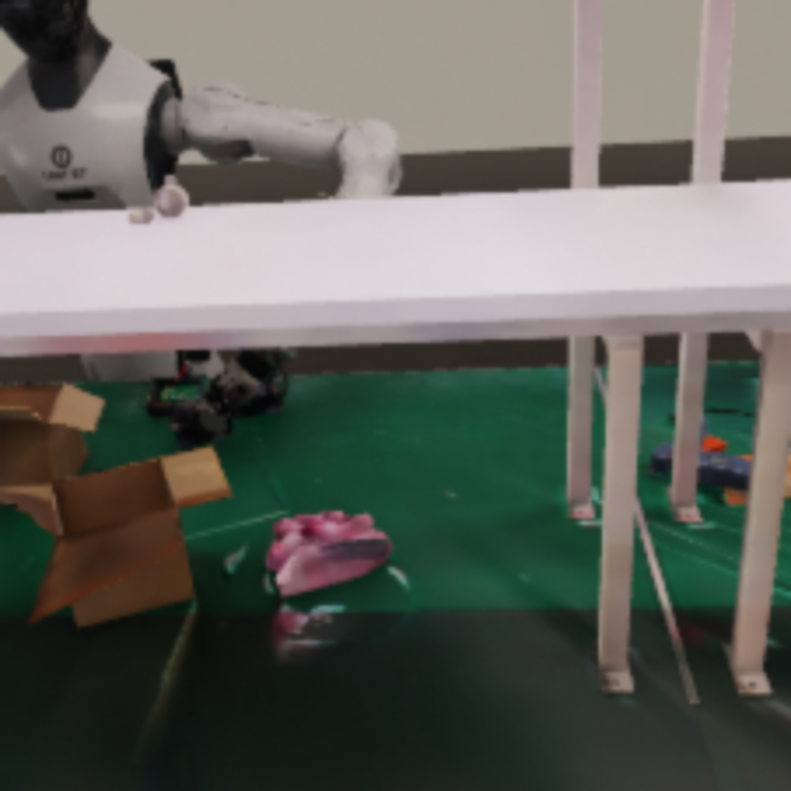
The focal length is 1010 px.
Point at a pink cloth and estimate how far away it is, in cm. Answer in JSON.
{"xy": [327, 554], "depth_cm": 128.9}
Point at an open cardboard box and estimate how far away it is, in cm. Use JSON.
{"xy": [22, 418], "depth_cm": 145.6}
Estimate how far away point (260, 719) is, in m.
1.12
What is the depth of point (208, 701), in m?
1.15
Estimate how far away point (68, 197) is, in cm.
174.3
